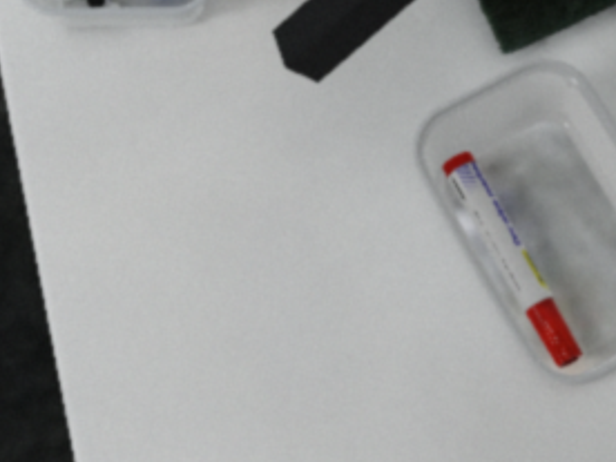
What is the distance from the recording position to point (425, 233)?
4.396ft

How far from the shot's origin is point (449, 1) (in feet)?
4.540

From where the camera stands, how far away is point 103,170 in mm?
1365

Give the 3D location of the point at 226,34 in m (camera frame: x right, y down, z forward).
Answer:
(-0.047, -0.114, 1.387)

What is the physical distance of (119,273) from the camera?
1345mm

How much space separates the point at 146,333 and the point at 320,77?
0.205 metres

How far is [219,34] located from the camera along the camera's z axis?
1387 mm

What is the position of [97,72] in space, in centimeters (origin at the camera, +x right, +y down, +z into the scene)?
(-12.2, -9.2, 138.5)

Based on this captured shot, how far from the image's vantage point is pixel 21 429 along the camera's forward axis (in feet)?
7.390

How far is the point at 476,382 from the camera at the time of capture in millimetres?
1310

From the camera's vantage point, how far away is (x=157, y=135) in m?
1.370
